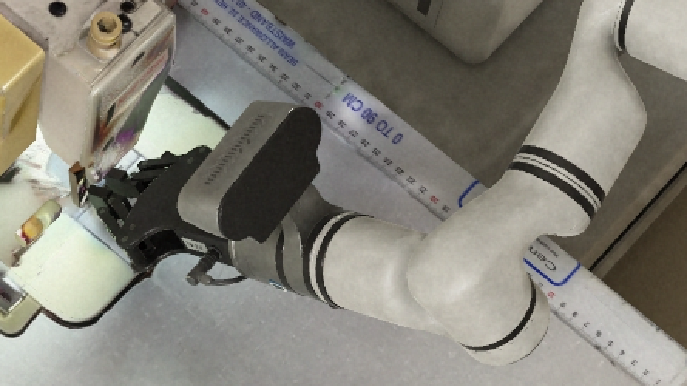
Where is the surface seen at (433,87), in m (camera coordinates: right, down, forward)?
(0.071, -0.084, 3.195)

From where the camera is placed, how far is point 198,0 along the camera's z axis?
8.790ft

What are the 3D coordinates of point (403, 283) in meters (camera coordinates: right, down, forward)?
(0.035, 0.053, 2.374)

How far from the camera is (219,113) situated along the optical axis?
264.6 cm

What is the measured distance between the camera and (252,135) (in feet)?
7.825

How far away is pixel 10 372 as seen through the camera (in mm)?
2549

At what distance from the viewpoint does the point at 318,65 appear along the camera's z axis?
2.670 m

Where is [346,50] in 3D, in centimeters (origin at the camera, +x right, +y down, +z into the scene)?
(0.2, -11.3, 320.3)

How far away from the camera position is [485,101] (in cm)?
319.6

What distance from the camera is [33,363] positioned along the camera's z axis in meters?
2.554

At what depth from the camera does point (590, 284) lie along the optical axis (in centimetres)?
262.5

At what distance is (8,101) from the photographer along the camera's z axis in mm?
2387
